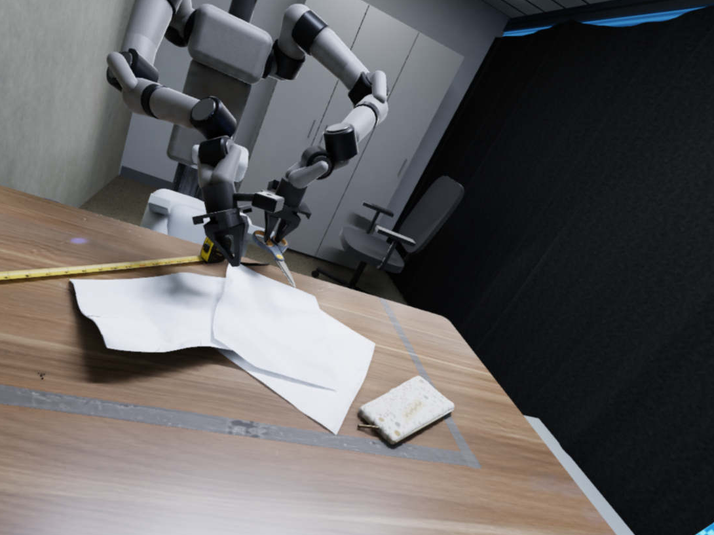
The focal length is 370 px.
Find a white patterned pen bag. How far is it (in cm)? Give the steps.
Position in the image: (419, 406)
Endpoints: (391, 390), (415, 432)
Size in pixels = √((415 − 391)² + (432 − 390)²) = 48 px
Physical size ≈ 7.5 cm
Distance = focal length × physical size ÷ size in pixels = 370 × 7.5 ÷ 48 = 57.8 cm
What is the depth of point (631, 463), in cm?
147.8
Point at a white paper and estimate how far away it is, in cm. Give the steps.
Position in the image: (268, 329)
Endpoints: (218, 302), (330, 350)
Size in pixels = √((330 − 218)² + (350 − 302)²) = 122 px
Physical size ≈ 21.9 cm
Distance = focal length × physical size ÷ size in pixels = 370 × 21.9 ÷ 122 = 66.4 cm
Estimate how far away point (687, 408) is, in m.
1.374
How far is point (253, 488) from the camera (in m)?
0.409
